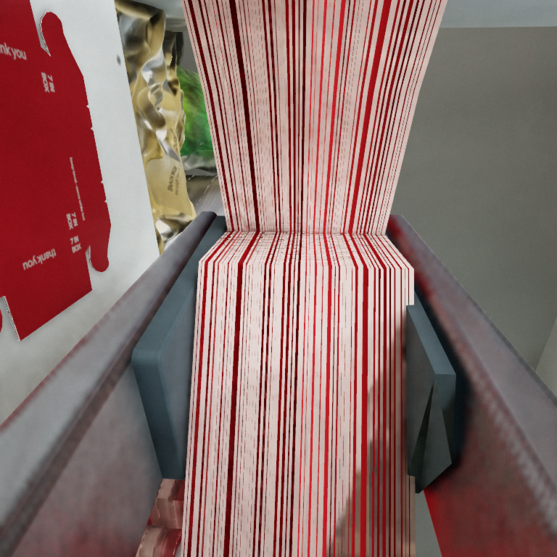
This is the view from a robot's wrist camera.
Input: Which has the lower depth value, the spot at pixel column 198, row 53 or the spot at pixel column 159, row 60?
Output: The spot at pixel column 198, row 53.
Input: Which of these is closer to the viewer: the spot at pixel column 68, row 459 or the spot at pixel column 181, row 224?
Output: The spot at pixel column 68, row 459.
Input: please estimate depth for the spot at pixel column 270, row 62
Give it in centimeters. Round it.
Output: About 5 centimeters.
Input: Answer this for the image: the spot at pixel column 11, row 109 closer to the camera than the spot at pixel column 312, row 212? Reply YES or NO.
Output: NO.
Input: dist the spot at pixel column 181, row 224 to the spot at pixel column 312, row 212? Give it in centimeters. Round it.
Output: About 83 centimeters.
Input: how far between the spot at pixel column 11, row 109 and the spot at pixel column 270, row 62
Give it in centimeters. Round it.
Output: About 34 centimeters.
